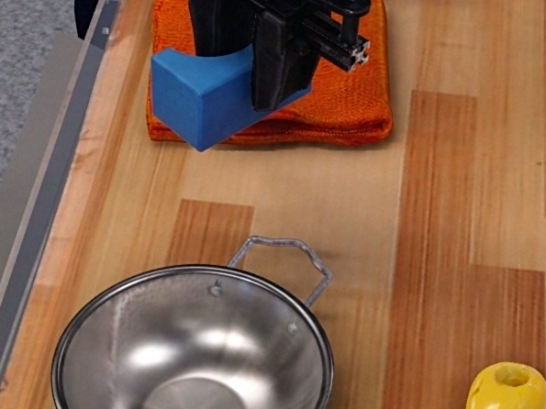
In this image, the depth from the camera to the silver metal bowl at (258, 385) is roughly 56.9cm.
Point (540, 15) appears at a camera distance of 74.0cm.
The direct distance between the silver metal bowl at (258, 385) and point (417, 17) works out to 23.9cm.
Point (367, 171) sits 65.8cm from the camera.
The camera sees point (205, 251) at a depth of 62.2cm.
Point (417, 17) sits 73.5cm from the camera.
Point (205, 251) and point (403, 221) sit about 8.3cm from each other.
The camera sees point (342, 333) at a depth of 59.3cm.
